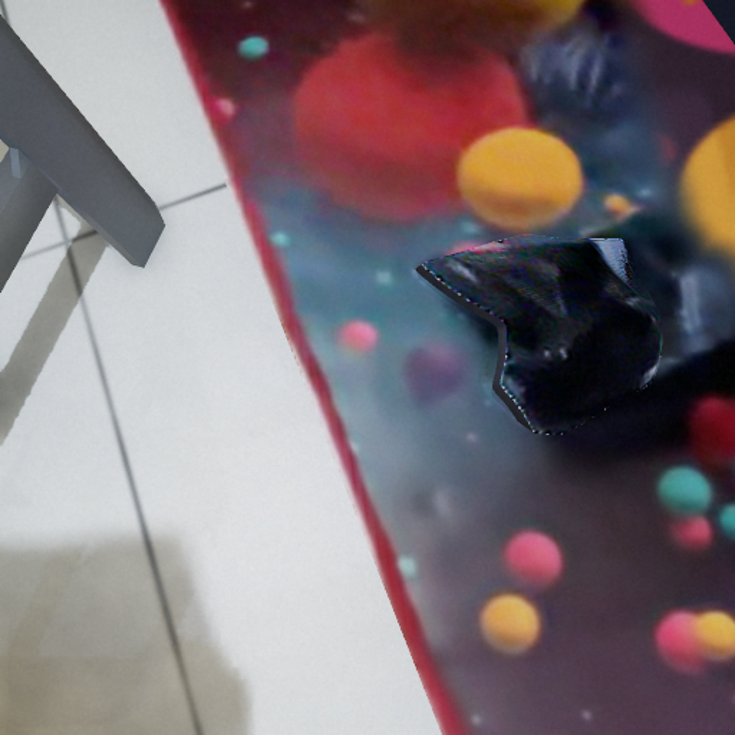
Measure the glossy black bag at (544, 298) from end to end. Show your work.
True size: about 11.5 cm
Endpoints: (509, 238), (608, 407)
Size in pixels = sqrt((608 - 509)^2 + (407 - 238)^2) = 196 px
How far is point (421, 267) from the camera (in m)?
0.61
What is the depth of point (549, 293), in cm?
57.4
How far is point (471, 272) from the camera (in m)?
0.60
